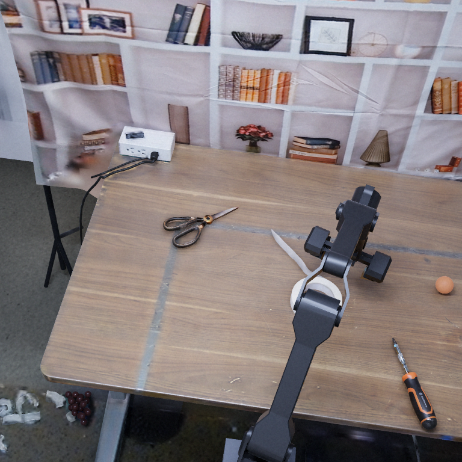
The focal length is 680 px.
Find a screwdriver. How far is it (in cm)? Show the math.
Pixel: (412, 386)
Edge pixels: (392, 338), (432, 428)
Size in the image = √((432 − 392)² + (428 − 338)²) = 98 px
Physical size ≈ 21.4 cm
Depth = focal length × physical size / size in the image = 680 × 21.4 / 98 = 148.5 cm
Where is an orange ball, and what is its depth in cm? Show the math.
Pixel: (442, 284)
Edge pixels: (435, 284), (453, 284)
Size in the image = 453 − 435 = 18 px
Physical size ≈ 4.0 cm
Depth = focal length × physical size / size in the image = 680 × 4.0 / 18 = 151.1 cm
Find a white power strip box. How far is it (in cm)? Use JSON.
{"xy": [152, 142], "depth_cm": 179.9}
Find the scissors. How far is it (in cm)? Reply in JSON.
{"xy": [190, 219], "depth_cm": 169.1}
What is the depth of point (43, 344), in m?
2.42
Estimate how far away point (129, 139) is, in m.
1.80
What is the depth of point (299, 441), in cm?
226.1
